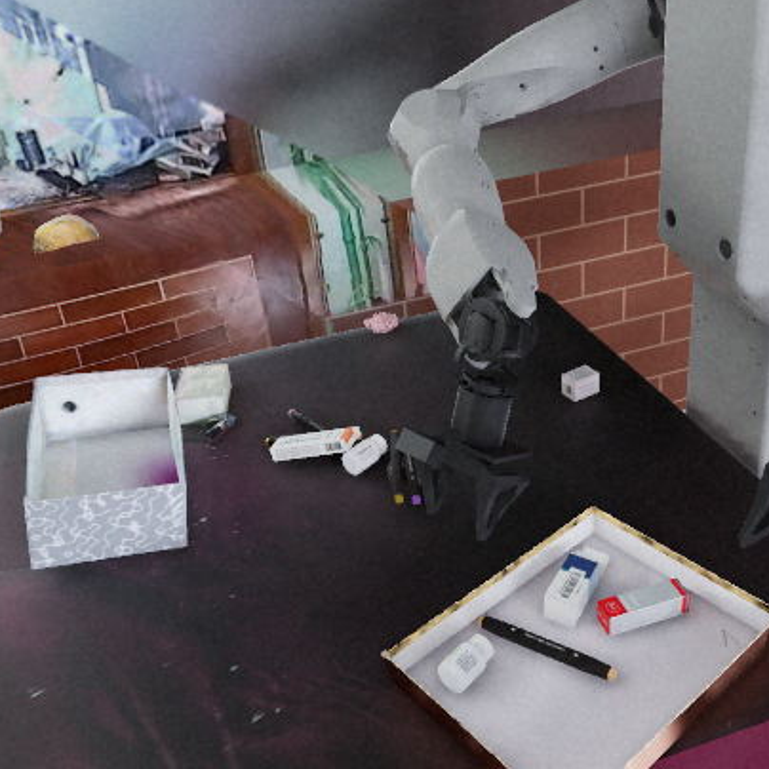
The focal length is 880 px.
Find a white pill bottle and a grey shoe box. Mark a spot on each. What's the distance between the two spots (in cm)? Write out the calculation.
White pill bottle: pixel (476, 653), depth: about 88.5 cm
Grey shoe box: pixel (132, 486), depth: about 123.5 cm
Offset in the image plane: about 45.4 cm
Depth offset = 123.5 - 88.5 = 35.0 cm
Total distance = sqrt(offset in the image plane^2 + depth offset^2) = sqrt(45.4^2 + 35.0^2) = 57.3 cm
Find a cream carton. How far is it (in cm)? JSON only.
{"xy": [204, 396], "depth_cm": 137.0}
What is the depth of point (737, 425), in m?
1.24
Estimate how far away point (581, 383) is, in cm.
132.2
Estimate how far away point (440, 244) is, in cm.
100.6
